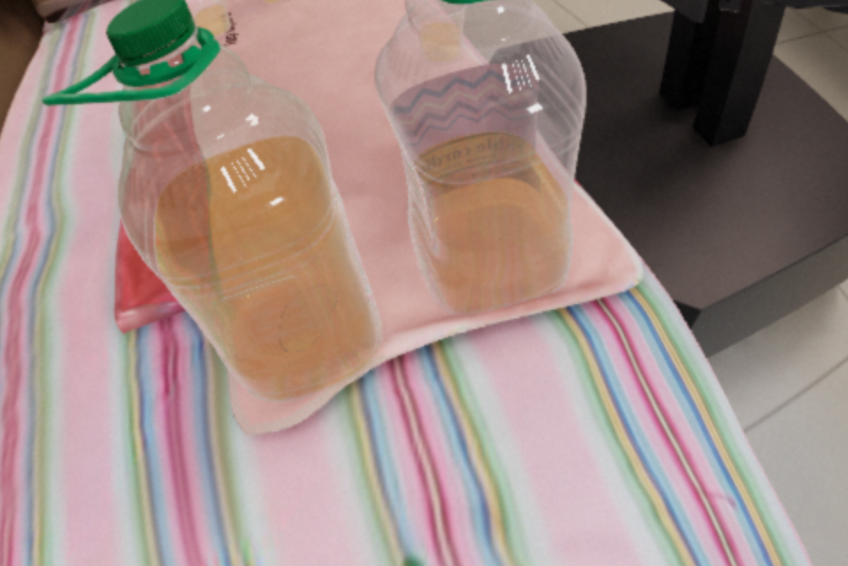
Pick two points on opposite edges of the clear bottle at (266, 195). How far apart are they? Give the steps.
Real span ≈ 10.9 cm
Edge pixels: (152, 269), (328, 156)
Apparent span = √((328 − 152)² + (269 − 156)²) = 209 px
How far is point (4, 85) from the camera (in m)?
0.839
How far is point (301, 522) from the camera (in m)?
0.362
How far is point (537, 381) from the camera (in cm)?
38.2
